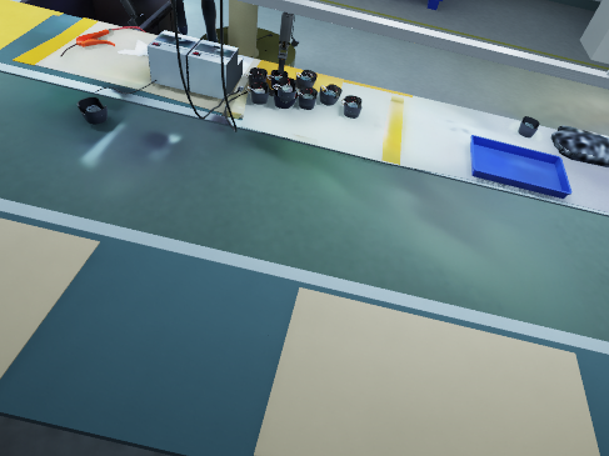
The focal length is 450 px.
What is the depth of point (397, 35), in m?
0.970
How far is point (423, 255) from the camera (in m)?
1.275
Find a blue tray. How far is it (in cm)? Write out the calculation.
Position in the image: (549, 173)
Edge pixels: (470, 154), (567, 179)
Span in pixels = sqrt((567 - 470)^2 + (179 - 154)^2) = 100 px
Physical span ≈ 35.5 cm
Depth = focal length * physical span / span in pixels = 450 * 35.5 / 100 = 159.8 cm
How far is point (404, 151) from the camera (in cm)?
159.0
